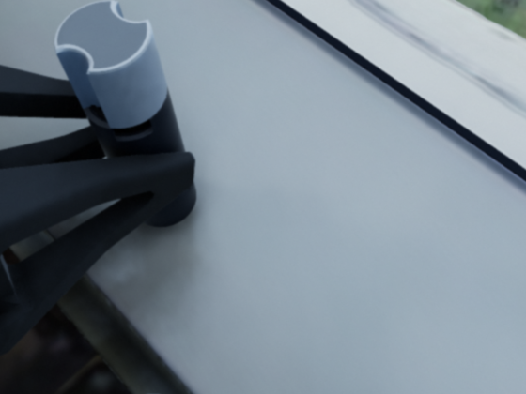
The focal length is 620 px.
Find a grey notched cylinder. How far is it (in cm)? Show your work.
Pixel: (91, 63)
Endpoints: (87, 4), (143, 121)
Span in pixels = sqrt((143 - 87)^2 + (121 - 4)^2) = 130 px
True span ≈ 3.2 cm
Distance from the camera = focal length * true span / span in pixels = 620 * 3.2 / 130 = 15.3 cm
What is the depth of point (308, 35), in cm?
25.9
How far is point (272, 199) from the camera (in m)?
0.219
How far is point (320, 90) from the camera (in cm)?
24.4
